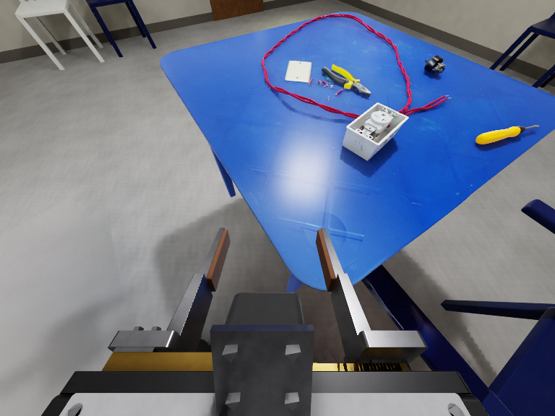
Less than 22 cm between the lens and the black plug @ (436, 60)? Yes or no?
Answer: no
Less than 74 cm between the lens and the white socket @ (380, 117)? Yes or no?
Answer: yes
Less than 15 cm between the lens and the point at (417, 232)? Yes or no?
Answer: no
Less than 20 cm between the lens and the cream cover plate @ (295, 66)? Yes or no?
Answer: no
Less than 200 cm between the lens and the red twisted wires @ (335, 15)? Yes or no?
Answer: yes
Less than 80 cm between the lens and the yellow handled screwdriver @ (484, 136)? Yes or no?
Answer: yes
